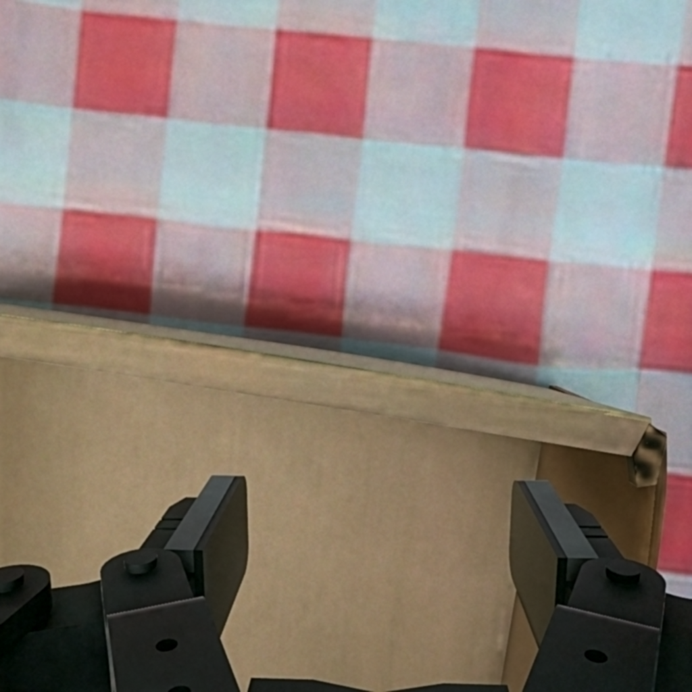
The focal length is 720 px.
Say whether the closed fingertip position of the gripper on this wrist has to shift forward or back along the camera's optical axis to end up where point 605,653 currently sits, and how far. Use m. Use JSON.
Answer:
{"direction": "back", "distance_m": 0.072}

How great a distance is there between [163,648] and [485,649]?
245 millimetres

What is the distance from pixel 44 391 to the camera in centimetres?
30.0

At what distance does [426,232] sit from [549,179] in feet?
0.175

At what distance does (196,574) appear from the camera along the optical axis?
0.119 m

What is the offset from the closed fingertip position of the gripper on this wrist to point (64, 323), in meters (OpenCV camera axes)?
(-0.084, -0.044, 0.044)

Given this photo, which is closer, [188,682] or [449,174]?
[188,682]

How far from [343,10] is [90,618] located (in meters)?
0.257

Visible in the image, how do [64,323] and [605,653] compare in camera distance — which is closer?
[605,653]

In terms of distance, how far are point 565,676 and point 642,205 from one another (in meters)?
0.250

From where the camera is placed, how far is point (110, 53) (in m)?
0.295

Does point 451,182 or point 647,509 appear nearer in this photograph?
point 647,509

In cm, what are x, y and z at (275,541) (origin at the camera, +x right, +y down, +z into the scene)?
(-2.9, 8.1, 29.9)

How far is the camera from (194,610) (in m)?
0.090

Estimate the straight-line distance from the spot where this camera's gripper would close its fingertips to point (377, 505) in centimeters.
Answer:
14.6

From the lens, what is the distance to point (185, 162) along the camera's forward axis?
11.66 inches

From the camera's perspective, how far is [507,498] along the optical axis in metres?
0.294

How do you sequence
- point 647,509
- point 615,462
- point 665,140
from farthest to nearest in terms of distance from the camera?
point 665,140, point 615,462, point 647,509

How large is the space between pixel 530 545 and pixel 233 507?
0.189 ft

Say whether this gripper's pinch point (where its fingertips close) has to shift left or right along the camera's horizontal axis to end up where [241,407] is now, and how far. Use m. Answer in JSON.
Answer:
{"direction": "left", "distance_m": 0.050}

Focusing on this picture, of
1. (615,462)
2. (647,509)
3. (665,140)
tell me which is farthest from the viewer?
(665,140)

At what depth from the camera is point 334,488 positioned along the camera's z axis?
297mm

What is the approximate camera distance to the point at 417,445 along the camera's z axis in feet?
0.966

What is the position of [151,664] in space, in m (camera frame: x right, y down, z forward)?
(-0.021, 0.035, 0.079)

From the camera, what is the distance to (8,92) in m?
0.298

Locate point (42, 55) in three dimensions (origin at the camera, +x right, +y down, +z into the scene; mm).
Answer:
(-125, -120, 297)

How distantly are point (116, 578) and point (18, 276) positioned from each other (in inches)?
9.01
